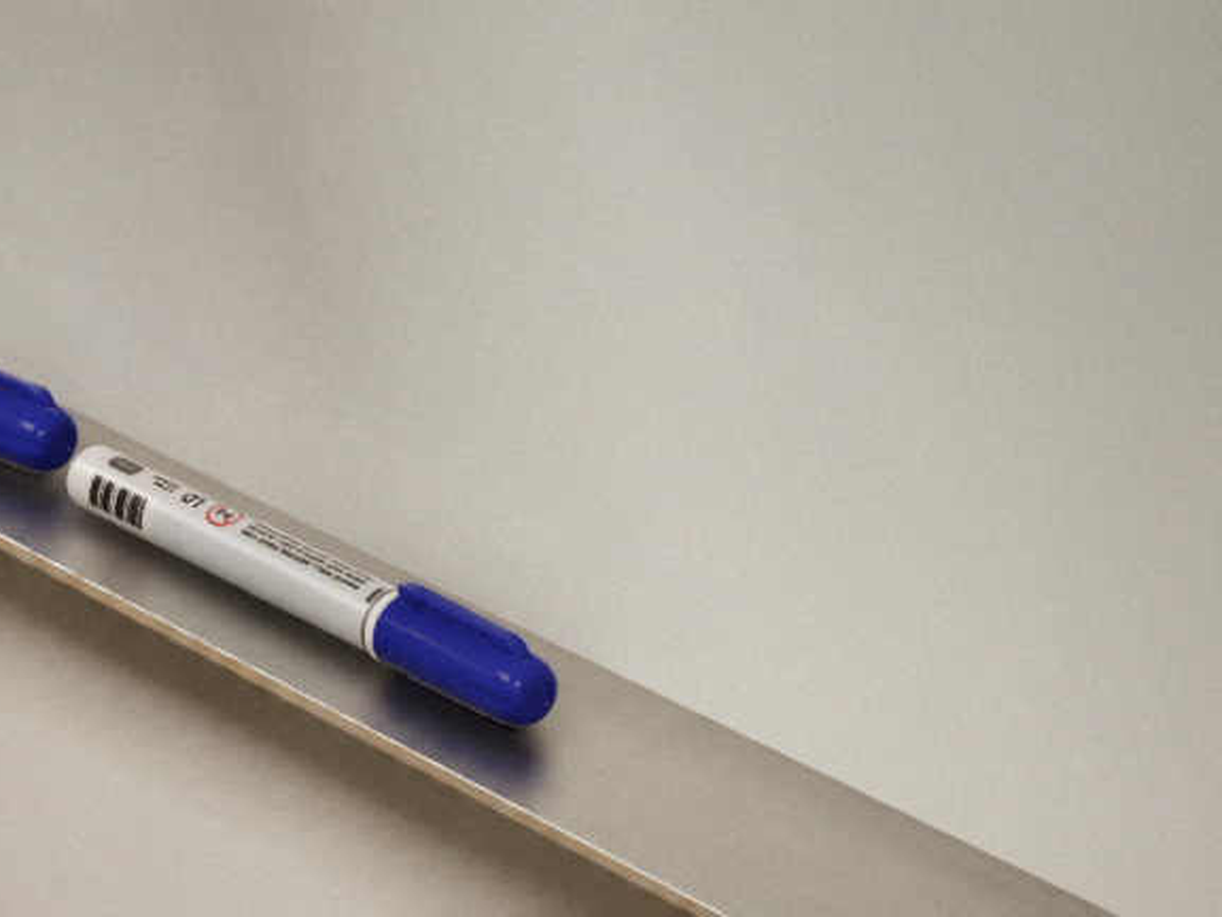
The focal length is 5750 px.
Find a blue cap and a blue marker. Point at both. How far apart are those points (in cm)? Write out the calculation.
Blue cap: pixel (491, 659), depth: about 116.1 cm
Blue marker: pixel (321, 580), depth: about 119.4 cm
Offset across the image: about 3.8 cm
Depth offset = 119.4 - 116.1 = 3.3 cm
Straight-line distance = sqrt(offset across the image^2 + depth offset^2) = sqrt(3.8^2 + 3.3^2) = 5.0 cm
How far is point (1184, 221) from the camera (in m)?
1.038
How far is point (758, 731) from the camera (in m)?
1.154
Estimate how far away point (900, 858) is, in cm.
112.4
